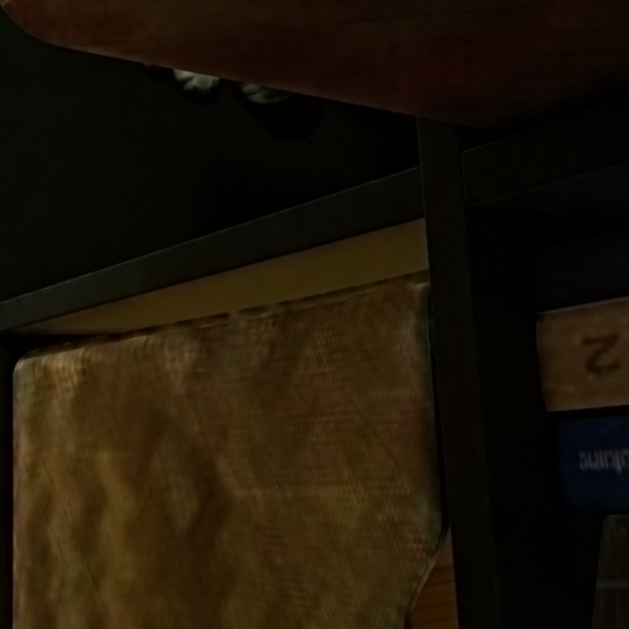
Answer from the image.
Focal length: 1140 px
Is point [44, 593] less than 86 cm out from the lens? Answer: yes
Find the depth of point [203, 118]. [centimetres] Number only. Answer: 70.5
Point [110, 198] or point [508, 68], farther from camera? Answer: point [110, 198]
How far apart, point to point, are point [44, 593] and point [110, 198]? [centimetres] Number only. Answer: 22.7
